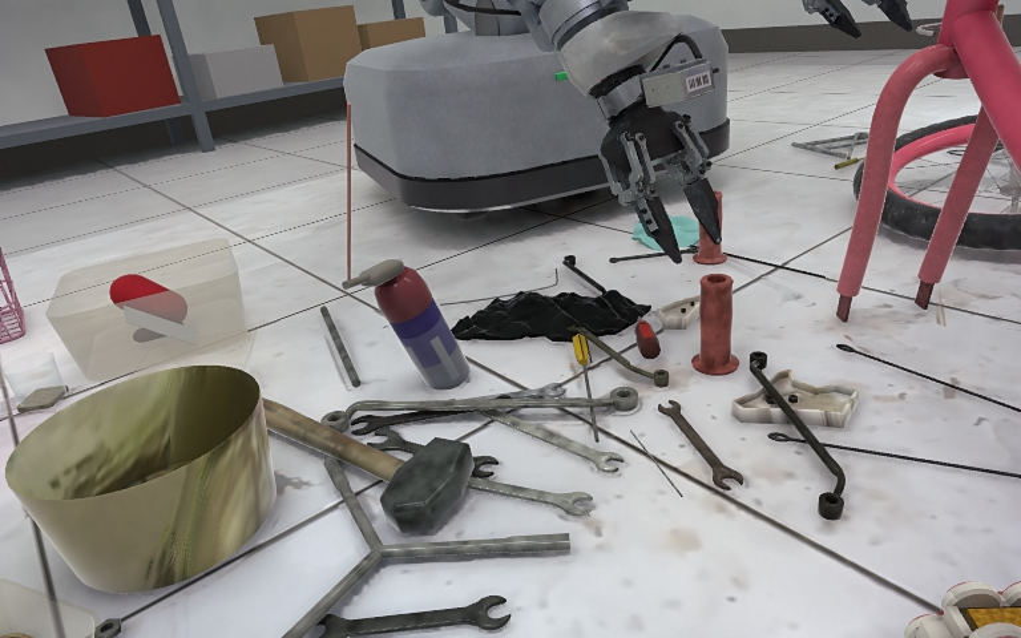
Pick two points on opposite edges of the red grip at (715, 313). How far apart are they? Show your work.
Physical size ≈ 9.2 cm
Edge pixels: (715, 273), (715, 376)
Size in pixels = 376 - 273 = 103 px
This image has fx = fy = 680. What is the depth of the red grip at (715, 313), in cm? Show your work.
Depth = focal length · physical size / size in pixels = 680 · 9.2 / 103 = 60.7 cm
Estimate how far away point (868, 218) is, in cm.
60.9
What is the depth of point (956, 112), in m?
1.48
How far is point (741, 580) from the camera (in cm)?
40.9
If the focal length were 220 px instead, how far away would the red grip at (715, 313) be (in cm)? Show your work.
Depth = focal length · physical size / size in pixels = 220 · 9.2 / 103 = 19.7 cm
